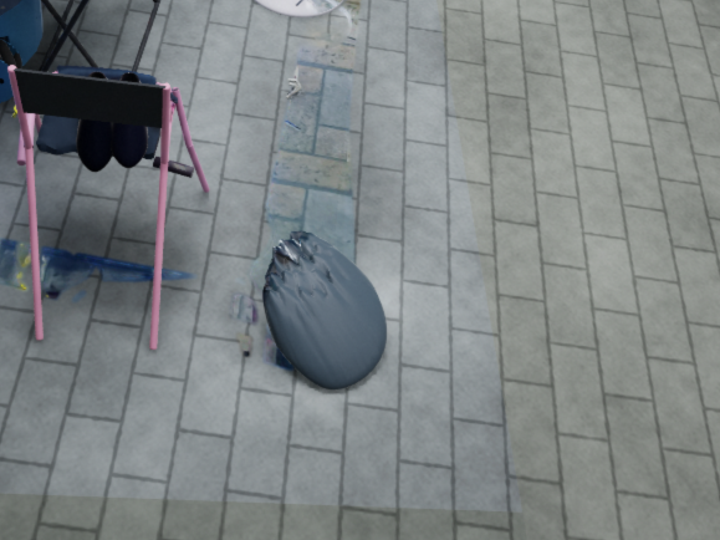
Operator: is the dark grey bag at [323, 316] nearer to camera compared to the pink folding chair at [59, 95]
Return a boolean.
Robot: false
Operator: is the surface at [342, 509] nearer to camera compared to the surface at [530, 56]
Return a boolean.
Robot: true
Operator: is the surface at [470, 72] nearer to camera compared to the surface at [32, 266]
Return a boolean.
Robot: false
Operator: Please report the distance between the lens and the surface at [547, 492]. Use m.
Robot: approximately 2.31 m
Operator: What's the z-distance of the surface at [106, 515] from the camera? Use m.
Robot: approximately 2.08 m
Operator: How far does the surface at [294, 290] lie from the point of view of this shot? Use m.
Robot: approximately 2.38 m
Operator: What is the true 3D distance from the dark grey bag at [323, 316] to the surface at [342, 509]? Use m.
Robot: approximately 0.45 m
